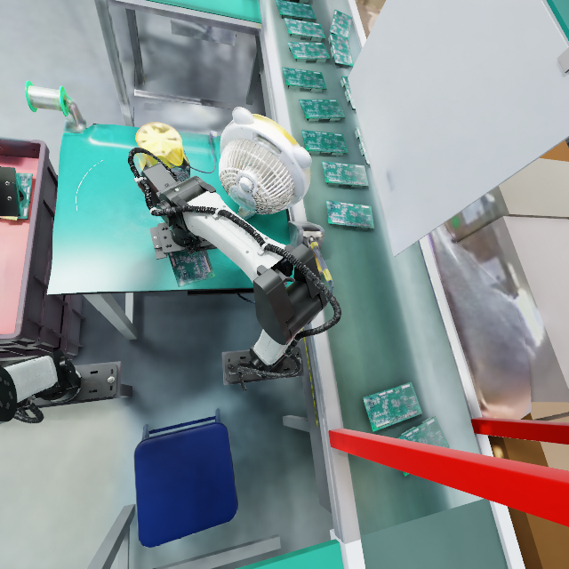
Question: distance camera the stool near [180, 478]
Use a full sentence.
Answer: The stool near [180, 478] lies at roughly 938 mm from the camera.

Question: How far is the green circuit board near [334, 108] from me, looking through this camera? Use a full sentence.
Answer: The picture puts the green circuit board near [334, 108] at a depth of 1189 mm.

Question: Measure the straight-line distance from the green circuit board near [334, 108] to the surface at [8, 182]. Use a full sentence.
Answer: The direct distance between the green circuit board near [334, 108] and the surface at [8, 182] works out to 1075 mm.

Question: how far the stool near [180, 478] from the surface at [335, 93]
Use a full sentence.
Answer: The vector from the stool near [180, 478] to the surface at [335, 93] has a length of 1447 mm.

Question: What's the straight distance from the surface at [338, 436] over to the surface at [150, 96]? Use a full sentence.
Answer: Between the surface at [338, 436] and the surface at [150, 96], the distance is 1955 mm.

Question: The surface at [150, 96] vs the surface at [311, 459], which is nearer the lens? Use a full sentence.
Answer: Between the surface at [150, 96] and the surface at [311, 459], the one more in the foreground is the surface at [311, 459].

